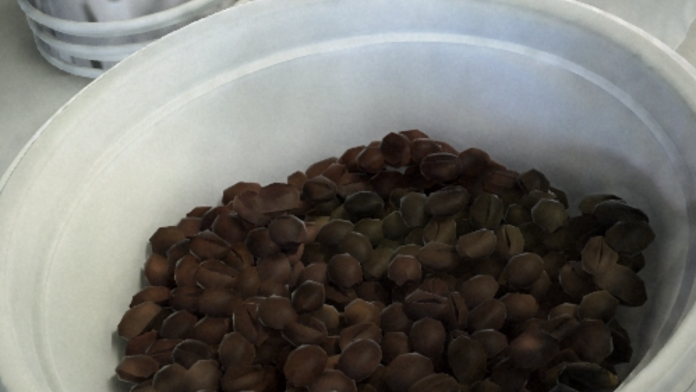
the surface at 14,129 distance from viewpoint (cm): 33.8
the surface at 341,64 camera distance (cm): 26.5
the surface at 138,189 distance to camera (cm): 25.0
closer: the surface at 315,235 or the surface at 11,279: surface at 11,279
